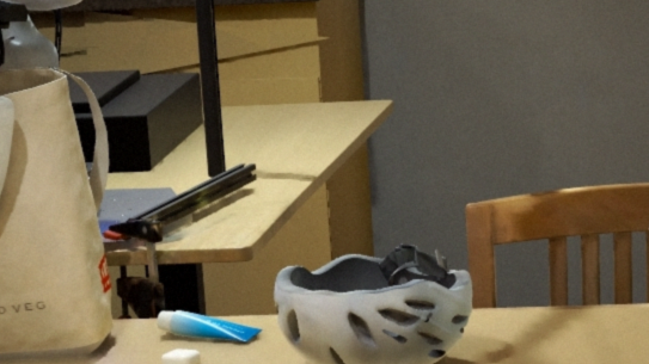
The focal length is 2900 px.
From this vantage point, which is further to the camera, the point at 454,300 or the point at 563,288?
the point at 563,288

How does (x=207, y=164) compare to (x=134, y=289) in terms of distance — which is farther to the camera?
(x=207, y=164)

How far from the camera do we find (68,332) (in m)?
3.647

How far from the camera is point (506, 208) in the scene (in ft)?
12.991

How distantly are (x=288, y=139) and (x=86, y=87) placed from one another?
1.006 m

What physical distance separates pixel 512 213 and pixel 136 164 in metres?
0.799

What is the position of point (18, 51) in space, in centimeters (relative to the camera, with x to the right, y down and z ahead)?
(-42.1, -17.9, 399.8)

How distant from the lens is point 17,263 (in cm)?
361.1

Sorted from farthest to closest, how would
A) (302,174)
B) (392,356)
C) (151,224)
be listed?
(302,174) → (151,224) → (392,356)

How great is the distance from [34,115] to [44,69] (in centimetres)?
16.8

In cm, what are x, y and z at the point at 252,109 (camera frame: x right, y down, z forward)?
(-12.6, -12.8, 508.5)

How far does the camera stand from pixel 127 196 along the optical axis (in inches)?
168.13

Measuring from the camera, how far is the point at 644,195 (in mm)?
3952

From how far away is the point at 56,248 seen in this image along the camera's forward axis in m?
3.622

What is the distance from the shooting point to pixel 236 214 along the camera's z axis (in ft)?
13.605

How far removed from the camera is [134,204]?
4201 mm

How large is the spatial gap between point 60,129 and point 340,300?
49.7cm
